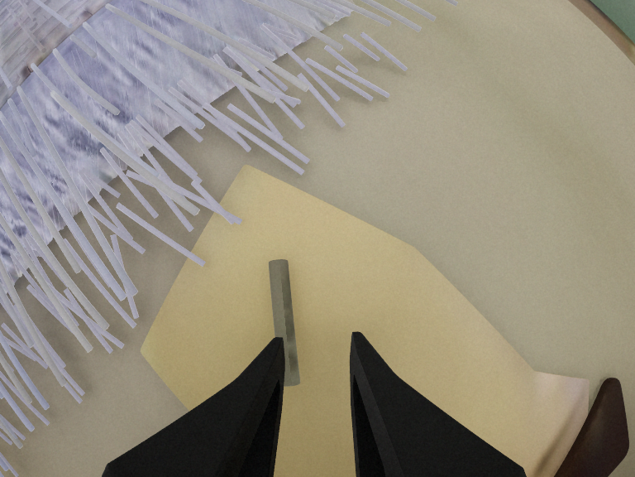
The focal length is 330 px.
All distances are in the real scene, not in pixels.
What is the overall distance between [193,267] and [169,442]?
95 millimetres

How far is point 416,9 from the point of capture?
0.358 feet

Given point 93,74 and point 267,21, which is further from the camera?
point 267,21

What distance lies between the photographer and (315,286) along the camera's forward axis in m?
0.13

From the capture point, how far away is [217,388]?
12.2cm

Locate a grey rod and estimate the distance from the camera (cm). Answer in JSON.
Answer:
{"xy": [287, 331], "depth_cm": 12.1}

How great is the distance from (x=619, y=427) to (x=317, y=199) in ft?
0.69

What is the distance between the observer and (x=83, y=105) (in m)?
0.11

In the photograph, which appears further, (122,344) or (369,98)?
(369,98)

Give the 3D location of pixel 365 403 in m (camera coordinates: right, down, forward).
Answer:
(0.012, 0.040, 0.073)

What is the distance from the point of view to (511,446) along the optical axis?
11.2cm

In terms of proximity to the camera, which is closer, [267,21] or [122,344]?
[122,344]

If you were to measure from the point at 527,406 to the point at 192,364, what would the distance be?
15.3 centimetres

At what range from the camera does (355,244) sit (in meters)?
0.14

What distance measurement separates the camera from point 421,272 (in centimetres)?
13.4

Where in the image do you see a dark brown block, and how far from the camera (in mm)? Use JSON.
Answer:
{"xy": [608, 429], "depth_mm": 104}

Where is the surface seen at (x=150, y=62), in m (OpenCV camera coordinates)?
(-0.080, -0.084, 0.127)

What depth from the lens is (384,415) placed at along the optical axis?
5.6 cm

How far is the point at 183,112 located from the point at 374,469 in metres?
0.12
